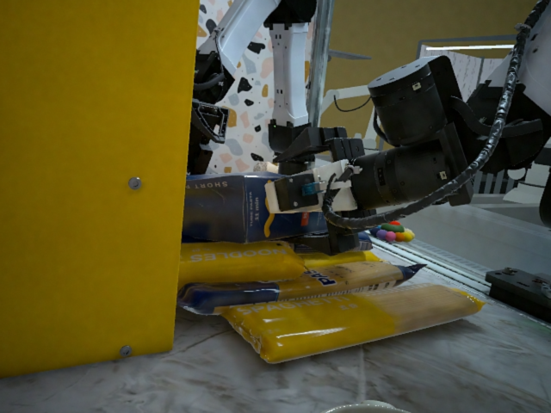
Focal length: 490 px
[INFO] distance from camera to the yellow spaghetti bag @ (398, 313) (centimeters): 45.9
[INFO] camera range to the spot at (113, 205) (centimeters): 34.3
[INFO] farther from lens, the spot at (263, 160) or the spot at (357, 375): spot at (263, 160)
